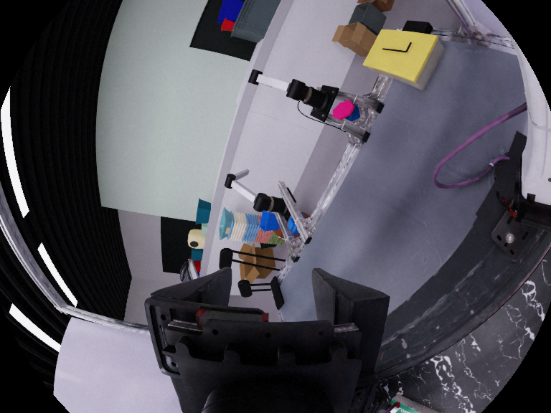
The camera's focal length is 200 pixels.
What vertical correction in the tool frame aligns the tool tip with point (x=453, y=330), in cm?
Estimate: 16.2 cm down.
Distance of point (x=413, y=267) from the gripper fingertips, in cm?
About 34.9 cm from point (x=413, y=267).
What's the forward offset of point (x=453, y=330) from the fingertips along the tool axis, in cm?
Approx. 7.1 cm.
left or right for point (x=453, y=330)
Easy: right.
Estimate the distance between the fingertips and point (x=342, y=268). (Unit: cm)
44.3 cm.
